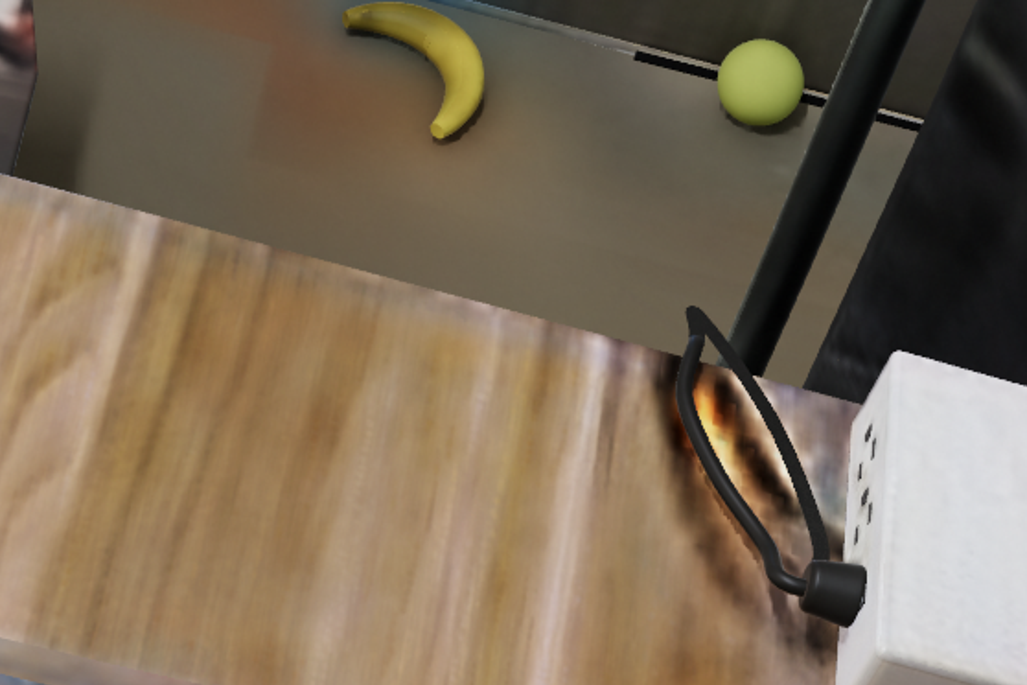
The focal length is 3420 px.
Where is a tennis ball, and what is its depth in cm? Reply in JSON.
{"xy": [775, 80], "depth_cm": 259.5}
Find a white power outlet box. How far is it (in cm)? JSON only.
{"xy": [994, 599], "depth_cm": 114.0}
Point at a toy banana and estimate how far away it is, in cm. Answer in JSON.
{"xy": [457, 74], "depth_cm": 257.6}
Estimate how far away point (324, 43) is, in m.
2.611
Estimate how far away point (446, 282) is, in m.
2.477
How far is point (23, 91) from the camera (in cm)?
203.2
